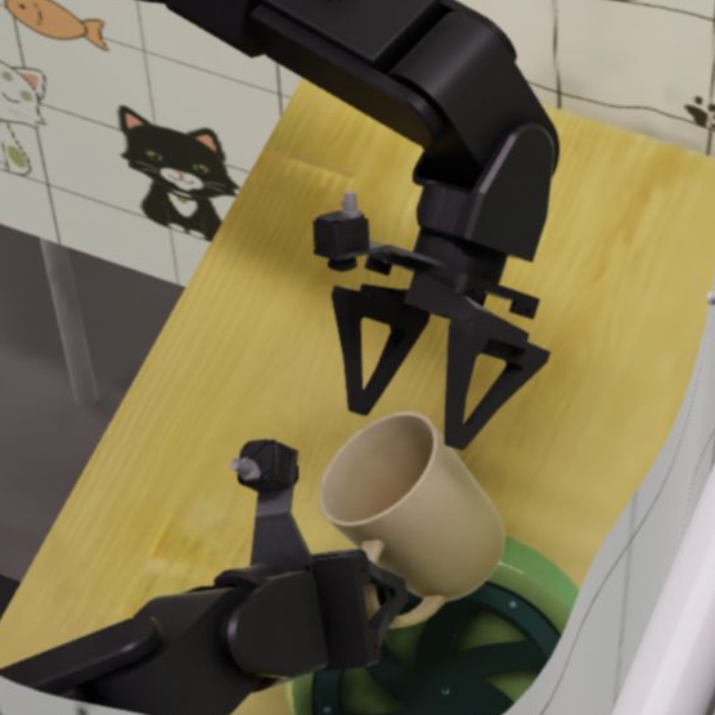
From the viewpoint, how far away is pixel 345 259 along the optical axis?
1.690m

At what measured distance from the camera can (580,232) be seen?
2.062 metres

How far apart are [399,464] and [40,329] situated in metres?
1.188

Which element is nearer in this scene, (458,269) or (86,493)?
(458,269)

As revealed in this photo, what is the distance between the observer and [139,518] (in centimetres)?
194.4

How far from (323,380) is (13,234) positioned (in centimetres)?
107.1

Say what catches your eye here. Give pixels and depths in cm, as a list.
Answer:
- beige mug (381,495): 181.2 cm

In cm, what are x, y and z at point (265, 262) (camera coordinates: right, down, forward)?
(-6.6, -6.8, 205.7)

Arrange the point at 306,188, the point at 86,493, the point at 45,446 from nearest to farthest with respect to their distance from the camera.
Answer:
the point at 86,493 < the point at 306,188 < the point at 45,446

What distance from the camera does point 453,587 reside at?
177.2 centimetres

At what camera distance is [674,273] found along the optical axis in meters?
2.040

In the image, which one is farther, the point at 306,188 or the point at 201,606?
the point at 306,188

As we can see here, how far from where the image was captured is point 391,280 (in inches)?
80.50

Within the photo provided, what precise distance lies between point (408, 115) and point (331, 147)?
0.413m

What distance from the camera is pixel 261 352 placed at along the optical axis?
201.5 centimetres

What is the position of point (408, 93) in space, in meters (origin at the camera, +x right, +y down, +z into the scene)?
(0.030, -0.157, 1.696)

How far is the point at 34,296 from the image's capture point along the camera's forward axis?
2.962 metres

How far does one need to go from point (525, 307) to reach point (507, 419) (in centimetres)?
26.2
